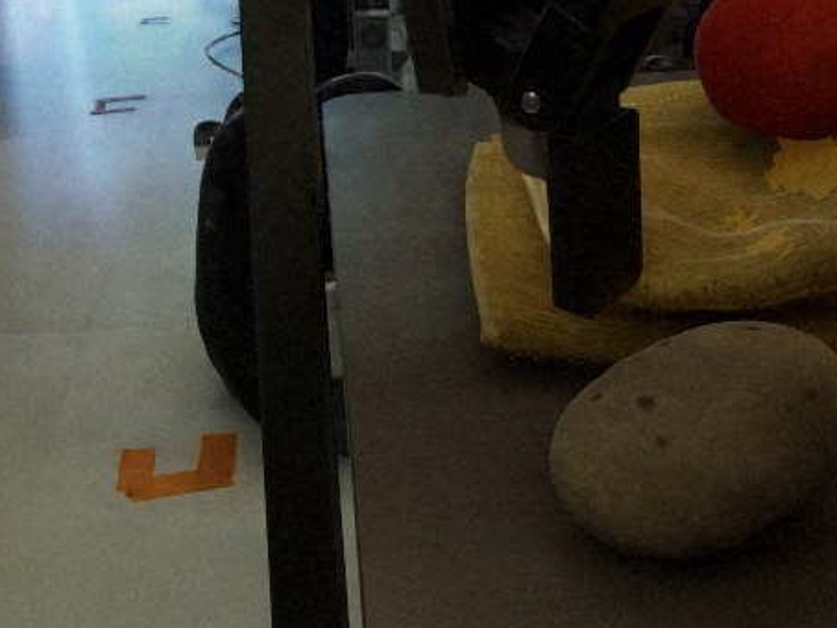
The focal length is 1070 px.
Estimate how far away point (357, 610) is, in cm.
115.1
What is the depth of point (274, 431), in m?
0.439
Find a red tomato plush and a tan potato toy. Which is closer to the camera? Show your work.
Red tomato plush: pixel (758, 45), depth ≈ 31.3 cm
Tan potato toy: pixel (738, 458), depth ≈ 18.3 cm
Comparison: 18.3 < 31.3
Closer to the camera: tan potato toy
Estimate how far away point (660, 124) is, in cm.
36.9
